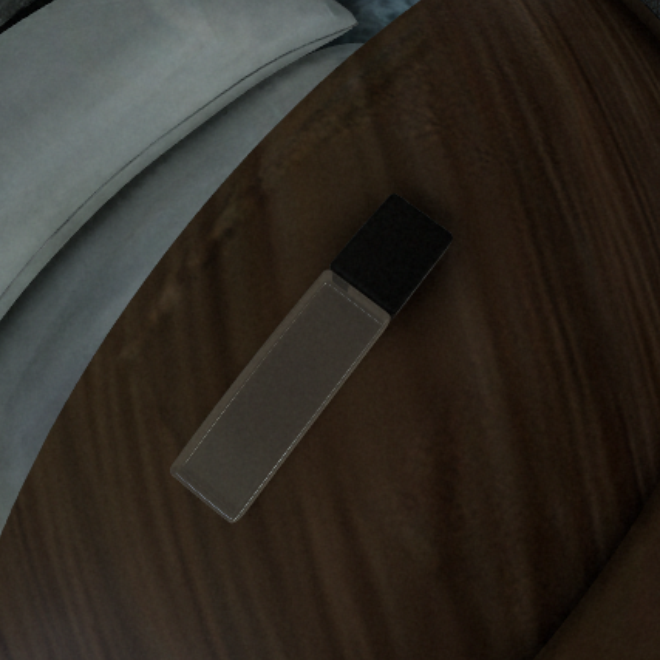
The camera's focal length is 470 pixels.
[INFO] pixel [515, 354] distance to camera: 3.4 inches
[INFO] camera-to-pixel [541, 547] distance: 3.1 inches
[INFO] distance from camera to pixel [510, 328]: 3.5 inches
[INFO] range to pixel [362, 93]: 4.0 inches
